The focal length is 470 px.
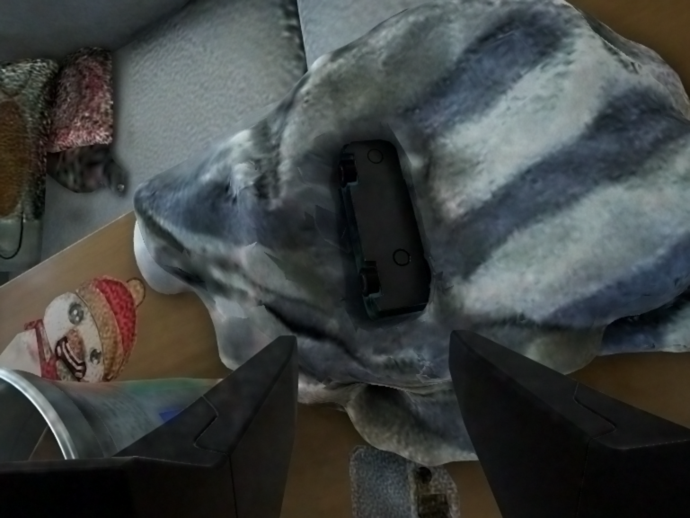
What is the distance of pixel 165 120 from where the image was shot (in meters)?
0.99

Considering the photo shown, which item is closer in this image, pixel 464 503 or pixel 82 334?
pixel 464 503

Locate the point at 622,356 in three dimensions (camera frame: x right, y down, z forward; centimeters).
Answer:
(10.8, 3.8, 18.2)

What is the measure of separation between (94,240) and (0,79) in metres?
0.99

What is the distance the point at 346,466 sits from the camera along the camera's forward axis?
213 millimetres

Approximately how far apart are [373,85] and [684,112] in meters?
0.12

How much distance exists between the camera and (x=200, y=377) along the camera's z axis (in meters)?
0.25

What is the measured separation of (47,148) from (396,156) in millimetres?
1161

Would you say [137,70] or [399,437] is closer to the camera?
[399,437]

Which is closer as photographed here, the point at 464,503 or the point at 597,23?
the point at 597,23

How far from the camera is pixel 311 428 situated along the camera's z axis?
22.2cm

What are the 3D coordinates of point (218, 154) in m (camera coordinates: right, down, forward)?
(-0.048, -0.040, 0.178)

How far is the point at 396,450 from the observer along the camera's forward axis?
0.19 metres

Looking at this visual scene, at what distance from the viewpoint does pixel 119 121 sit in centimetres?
104.8

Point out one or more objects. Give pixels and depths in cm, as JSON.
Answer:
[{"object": "toy car", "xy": [366, 164], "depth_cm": 17.4}]

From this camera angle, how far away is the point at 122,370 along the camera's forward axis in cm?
26.7

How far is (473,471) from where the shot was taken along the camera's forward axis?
19.4cm

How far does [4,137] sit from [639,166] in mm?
1193
